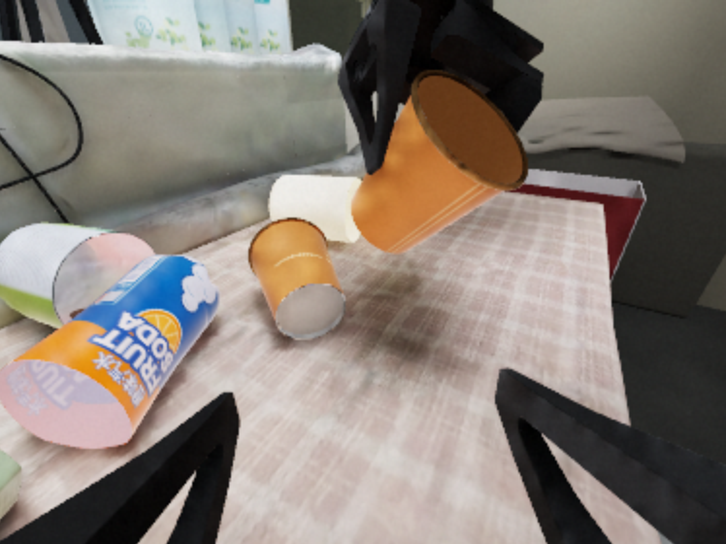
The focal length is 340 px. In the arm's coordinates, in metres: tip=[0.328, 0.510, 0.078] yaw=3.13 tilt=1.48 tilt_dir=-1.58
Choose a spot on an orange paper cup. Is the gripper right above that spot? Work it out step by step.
Orange paper cup: pixel (455, 125)
Going straight down, the gripper lands at: (366, 525)
Error right in the image ≈ 0.063 m
Error up in the image ≈ 0.149 m
Image right, in the arm's axes = (cos(yaw), sin(yaw)) = (cos(3.13), sin(3.13)) = (-1.000, 0.012)
Image up, in the arm's axes = (-sin(yaw), cos(yaw)) = (-0.012, -1.000)
Move = error right × image right + error up × image up = 0.063 × (-1.000, 0.012) + 0.149 × (-0.012, -1.000) = (-0.065, -0.148) m
Goal = tip + move = (0.328, 0.510) + (-0.065, -0.148) = (0.263, 0.362) m
Distance to move = √((-0.065)² + (-0.148)²) = 0.162 m
Lined up (within 0.02 m)? 0.162 ≥ 0.02, so no
